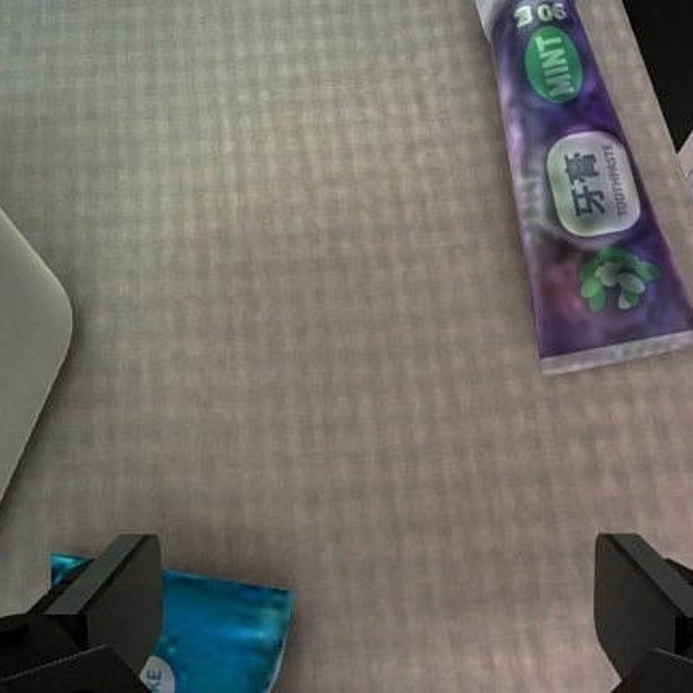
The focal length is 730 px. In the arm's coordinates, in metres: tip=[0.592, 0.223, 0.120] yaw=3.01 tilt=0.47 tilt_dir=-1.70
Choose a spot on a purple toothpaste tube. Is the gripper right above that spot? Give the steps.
Purple toothpaste tube: at (610, 254)
Where the gripper would land: (374, 585)
Offset right in the image ≈ 0.079 m
Offset up in the image ≈ 0.103 m
Image right, in the arm's axes = (cos(yaw), sin(yaw)) = (cos(3.01), sin(3.01)) = (-0.991, 0.131)
Image up, in the arm's axes = (-sin(yaw), cos(yaw)) = (-0.131, -0.991)
Move = offset right * image right + offset up * image up = 0.079 * (-0.991, 0.131) + 0.103 * (-0.131, -0.991) = (-0.092, -0.092) m
New position = tip + move = (0.592, 0.223) + (-0.092, -0.092) = (0.500, 0.131) m
Length of the move = sqrt((-0.092)^2 + (-0.092)^2) = 0.130 m
Lined up (within 0.02 m)? 0.130 >= 0.02, so no
